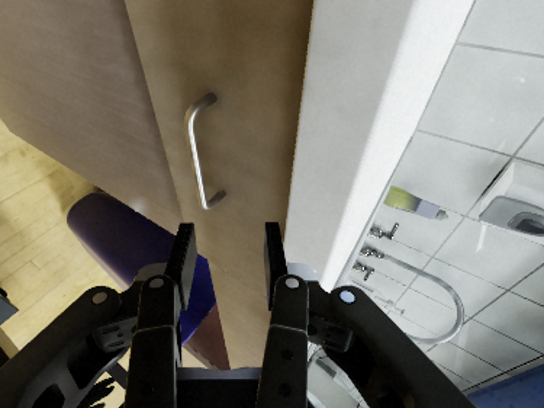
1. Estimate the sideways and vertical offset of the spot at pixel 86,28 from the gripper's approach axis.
Left 0.136 m, then up 0.094 m.
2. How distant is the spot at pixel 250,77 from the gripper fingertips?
0.104 m.
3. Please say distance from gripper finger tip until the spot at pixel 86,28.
0.249 m.
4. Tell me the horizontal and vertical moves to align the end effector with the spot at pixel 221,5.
Left 0.006 m, then up 0.106 m.
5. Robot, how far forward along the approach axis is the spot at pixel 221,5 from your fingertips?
0.080 m.
